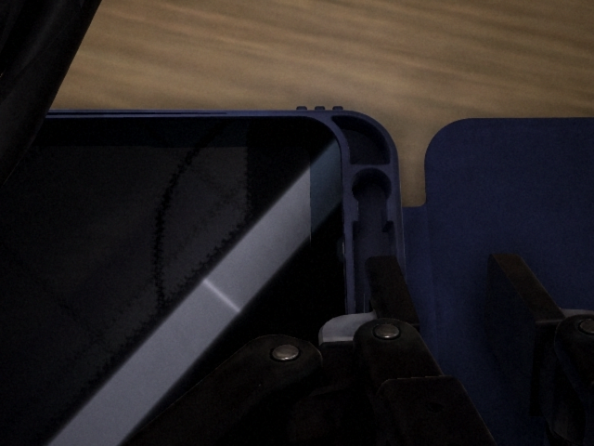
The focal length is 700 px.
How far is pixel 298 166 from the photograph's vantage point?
183 millimetres

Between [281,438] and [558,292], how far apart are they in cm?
9.6

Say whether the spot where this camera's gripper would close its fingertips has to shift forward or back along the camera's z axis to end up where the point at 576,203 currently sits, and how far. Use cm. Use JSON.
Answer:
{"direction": "forward", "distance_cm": 1.9}

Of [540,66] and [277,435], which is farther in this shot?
[540,66]

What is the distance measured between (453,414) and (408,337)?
29 mm

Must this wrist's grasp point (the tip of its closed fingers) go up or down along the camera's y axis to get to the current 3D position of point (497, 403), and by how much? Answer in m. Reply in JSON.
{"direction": "down", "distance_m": 0.028}

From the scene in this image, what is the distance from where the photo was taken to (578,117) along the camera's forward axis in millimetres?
197

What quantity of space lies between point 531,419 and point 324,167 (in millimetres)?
81

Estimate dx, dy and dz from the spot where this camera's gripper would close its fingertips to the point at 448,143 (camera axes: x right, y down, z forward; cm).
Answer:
(0.7, -3.9, 2.4)

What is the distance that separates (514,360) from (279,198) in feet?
0.229

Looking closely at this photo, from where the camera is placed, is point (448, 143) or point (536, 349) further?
point (448, 143)

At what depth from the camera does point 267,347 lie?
119mm

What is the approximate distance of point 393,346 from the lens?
118 millimetres

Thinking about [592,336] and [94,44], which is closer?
[592,336]

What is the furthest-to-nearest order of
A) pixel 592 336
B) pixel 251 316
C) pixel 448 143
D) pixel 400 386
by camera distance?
pixel 448 143 > pixel 251 316 > pixel 592 336 > pixel 400 386

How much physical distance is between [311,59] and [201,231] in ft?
0.211

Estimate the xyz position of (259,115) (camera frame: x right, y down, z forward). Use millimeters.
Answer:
(-10, -29, 186)

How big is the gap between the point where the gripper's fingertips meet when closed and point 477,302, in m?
0.016

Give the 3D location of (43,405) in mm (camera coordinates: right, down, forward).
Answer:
(-59, 43, 162)

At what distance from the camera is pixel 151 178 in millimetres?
181

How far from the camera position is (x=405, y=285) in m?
0.147

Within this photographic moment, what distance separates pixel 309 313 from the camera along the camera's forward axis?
17.1cm

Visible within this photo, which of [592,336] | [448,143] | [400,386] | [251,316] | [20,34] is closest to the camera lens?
[20,34]

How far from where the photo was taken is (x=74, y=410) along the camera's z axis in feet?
0.532

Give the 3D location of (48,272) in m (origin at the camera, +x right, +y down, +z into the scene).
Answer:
(-0.062, 0.012, 0.172)

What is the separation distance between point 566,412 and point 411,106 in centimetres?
10.2

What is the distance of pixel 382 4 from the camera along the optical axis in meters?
0.211
